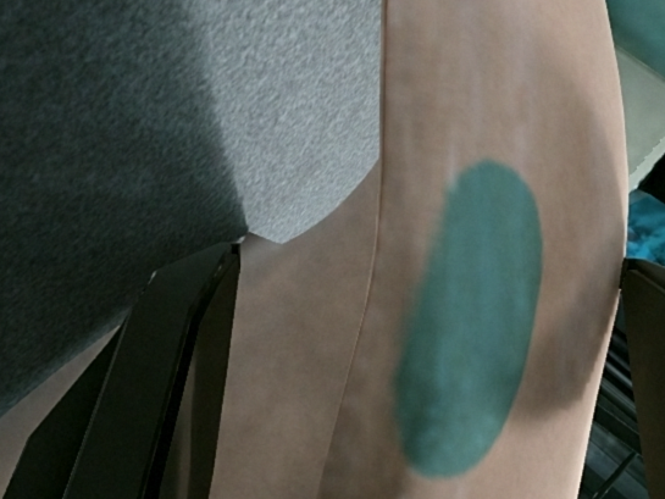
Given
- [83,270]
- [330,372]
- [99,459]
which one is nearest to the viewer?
[99,459]

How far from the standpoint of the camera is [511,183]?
0.279 ft

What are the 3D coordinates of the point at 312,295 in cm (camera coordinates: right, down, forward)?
(-0.4, 1.0, 17.8)

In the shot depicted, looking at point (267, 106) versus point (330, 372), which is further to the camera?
point (267, 106)

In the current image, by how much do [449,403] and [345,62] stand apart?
392 mm

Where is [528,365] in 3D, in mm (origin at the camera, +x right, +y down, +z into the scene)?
(22, 13, 89)

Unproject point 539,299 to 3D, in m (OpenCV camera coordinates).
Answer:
(0.023, 0.005, 0.089)

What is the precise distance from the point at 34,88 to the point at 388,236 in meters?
0.215

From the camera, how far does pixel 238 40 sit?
34.8 cm

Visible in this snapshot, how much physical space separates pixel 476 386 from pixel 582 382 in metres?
0.028

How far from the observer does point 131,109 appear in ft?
1.045

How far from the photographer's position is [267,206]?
512mm

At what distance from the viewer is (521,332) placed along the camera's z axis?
8.6 cm

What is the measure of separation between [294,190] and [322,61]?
0.395 ft

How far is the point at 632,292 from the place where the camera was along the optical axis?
112 mm

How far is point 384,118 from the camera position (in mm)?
84

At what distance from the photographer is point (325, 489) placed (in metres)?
0.087

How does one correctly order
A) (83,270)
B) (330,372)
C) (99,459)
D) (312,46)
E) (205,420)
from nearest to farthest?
1. (99,459)
2. (205,420)
3. (330,372)
4. (83,270)
5. (312,46)

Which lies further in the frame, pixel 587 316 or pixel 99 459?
pixel 587 316

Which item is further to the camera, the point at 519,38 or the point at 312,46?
the point at 312,46

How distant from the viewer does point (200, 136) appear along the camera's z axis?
0.379 meters

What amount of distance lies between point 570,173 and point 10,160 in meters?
0.236

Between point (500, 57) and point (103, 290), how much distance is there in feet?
1.157
